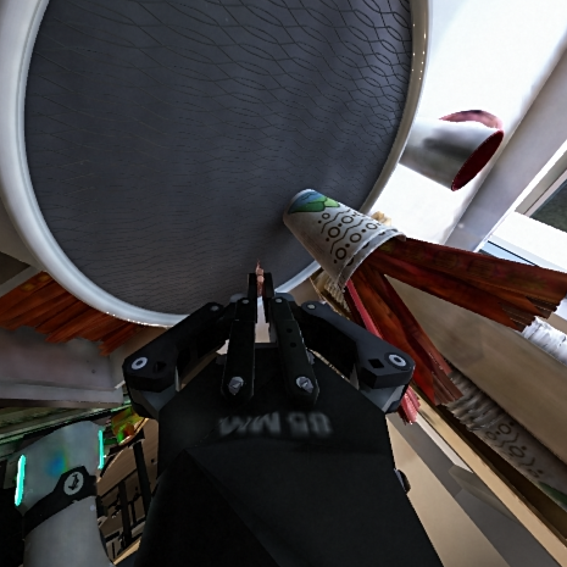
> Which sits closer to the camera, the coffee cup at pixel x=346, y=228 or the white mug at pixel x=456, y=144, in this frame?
the coffee cup
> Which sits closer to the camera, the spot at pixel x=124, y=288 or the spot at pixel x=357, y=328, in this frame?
the spot at pixel x=357, y=328
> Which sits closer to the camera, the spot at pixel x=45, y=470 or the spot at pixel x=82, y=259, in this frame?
the spot at pixel x=82, y=259
